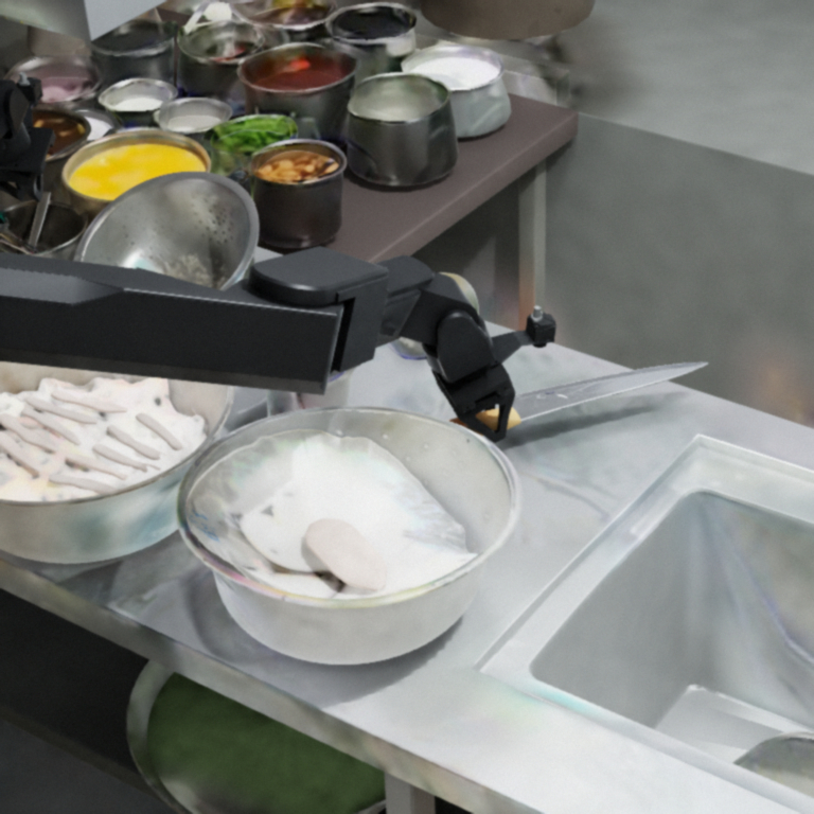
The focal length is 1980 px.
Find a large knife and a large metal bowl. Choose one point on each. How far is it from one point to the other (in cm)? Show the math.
Large knife: at (565, 396), depth ≈ 221.0 cm
Large metal bowl: at (478, 473), depth ≈ 200.4 cm
Offset across the image ≈ 13.1 cm
Depth offset = 221.0 - 200.4 = 20.6 cm
Total distance = √(offset across the image² + depth offset²) = √(13.1² + 20.6²) = 24.4 cm
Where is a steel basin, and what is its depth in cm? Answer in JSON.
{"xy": [145, 679], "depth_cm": 224.0}
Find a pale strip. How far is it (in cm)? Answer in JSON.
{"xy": [78, 417], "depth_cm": 217.0}
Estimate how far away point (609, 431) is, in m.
2.236
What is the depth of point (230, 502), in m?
1.993
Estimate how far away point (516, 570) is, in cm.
203.8
